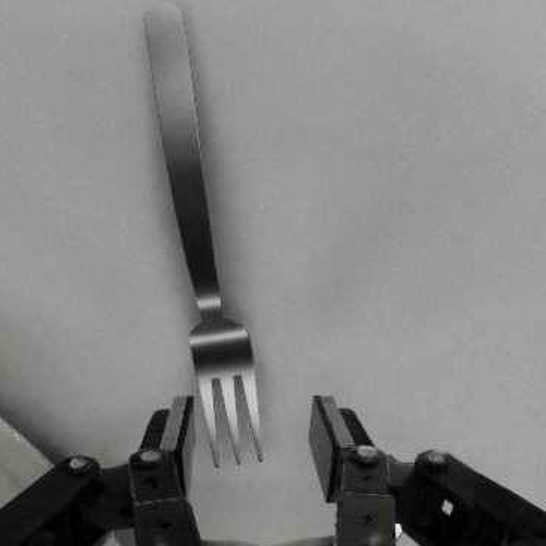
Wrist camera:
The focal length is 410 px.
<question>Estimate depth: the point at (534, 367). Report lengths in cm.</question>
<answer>The depth is 18.9 cm.</answer>
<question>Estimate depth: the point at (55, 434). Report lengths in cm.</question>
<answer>The depth is 17.4 cm.</answer>
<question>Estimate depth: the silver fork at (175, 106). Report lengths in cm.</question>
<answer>The depth is 14.4 cm.</answer>
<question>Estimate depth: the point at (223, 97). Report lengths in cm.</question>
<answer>The depth is 15.0 cm.</answer>
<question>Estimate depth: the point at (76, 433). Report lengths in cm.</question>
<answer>The depth is 17.5 cm.</answer>
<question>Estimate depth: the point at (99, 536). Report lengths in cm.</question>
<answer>The depth is 9.0 cm.</answer>
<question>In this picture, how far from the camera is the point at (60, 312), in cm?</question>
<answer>Its depth is about 16.2 cm.</answer>
